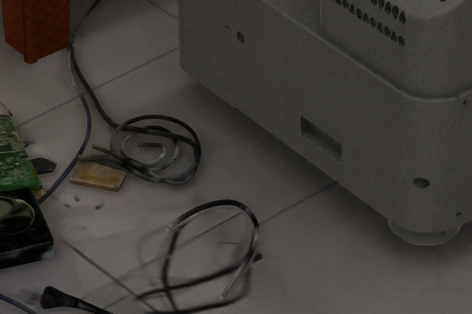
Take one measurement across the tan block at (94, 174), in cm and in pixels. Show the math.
Physical size ≈ 6.4 cm
Edges: (74, 171), (124, 180)
Size in the image = √((124 - 74)² + (180 - 171)²) = 51 px
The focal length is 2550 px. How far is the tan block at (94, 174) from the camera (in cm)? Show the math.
Distance from the camera = focal length × physical size / size in the image = 2550 × 6.4 / 51 = 320.0 cm
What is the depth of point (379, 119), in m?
2.91
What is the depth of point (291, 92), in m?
3.04
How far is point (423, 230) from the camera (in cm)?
294.1
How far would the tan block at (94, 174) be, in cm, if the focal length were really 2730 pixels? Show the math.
Distance from the camera = focal length × physical size / size in the image = 2730 × 6.4 / 51 = 342.6 cm
